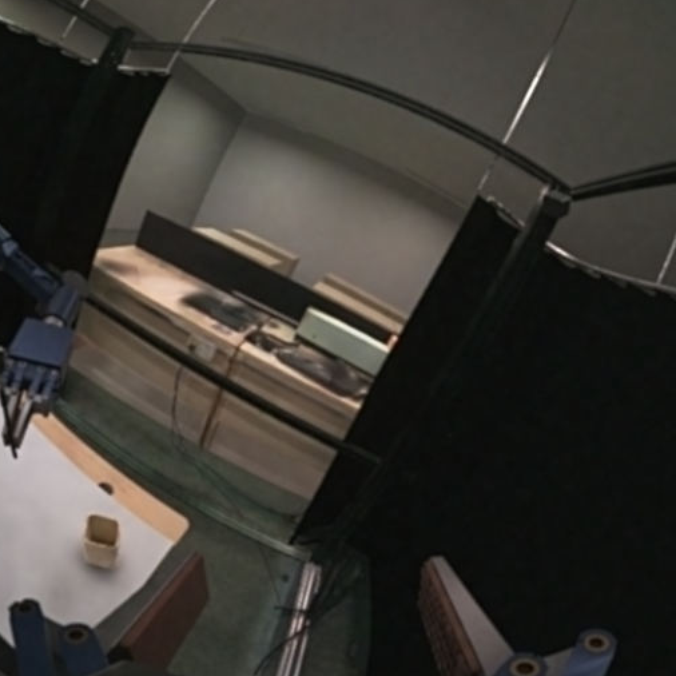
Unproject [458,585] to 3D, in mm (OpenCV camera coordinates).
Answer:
(35, 72, 80)

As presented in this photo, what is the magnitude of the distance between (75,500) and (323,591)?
1204mm

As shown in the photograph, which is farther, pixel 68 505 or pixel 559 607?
pixel 68 505

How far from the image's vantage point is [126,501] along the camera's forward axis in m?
0.766

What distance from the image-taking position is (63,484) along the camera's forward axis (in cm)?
66.7

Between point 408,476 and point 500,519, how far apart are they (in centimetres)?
46.9

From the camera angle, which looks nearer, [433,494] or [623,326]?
[623,326]

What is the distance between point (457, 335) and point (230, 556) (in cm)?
147.0

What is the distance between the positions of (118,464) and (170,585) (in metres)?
1.935

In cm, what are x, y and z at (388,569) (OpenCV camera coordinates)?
(25.5, 119.0, 151.4)

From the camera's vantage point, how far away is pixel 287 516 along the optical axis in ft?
6.023

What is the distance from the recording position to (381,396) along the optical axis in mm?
1396

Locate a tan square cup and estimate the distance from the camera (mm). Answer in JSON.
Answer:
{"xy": [100, 527], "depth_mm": 585}

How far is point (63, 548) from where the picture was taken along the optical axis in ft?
1.712

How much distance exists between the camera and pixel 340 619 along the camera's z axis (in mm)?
1312

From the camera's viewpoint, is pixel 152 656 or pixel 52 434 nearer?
pixel 152 656

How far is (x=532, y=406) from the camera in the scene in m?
1.155

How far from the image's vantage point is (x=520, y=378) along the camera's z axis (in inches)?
50.99
